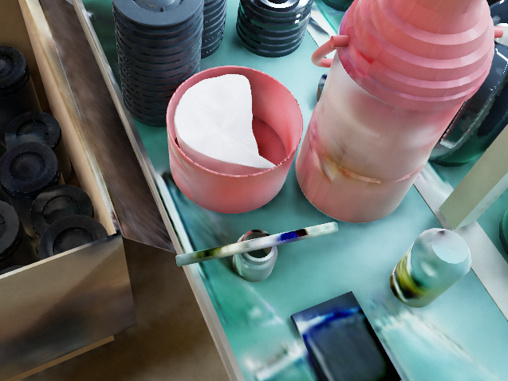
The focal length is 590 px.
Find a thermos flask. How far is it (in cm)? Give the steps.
Position in the image: (395, 99)
Edge pixels: (334, 35), (453, 117)
Size in pixels = √((453 - 334)² + (117 - 35)²) = 145 px
Real size ≈ 15.3 cm
Distance = focal length · real size / size in pixels = 590 · 15.3 / 145 = 62.3 cm
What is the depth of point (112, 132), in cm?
99.8
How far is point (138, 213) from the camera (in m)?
0.905
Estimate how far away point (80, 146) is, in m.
0.892
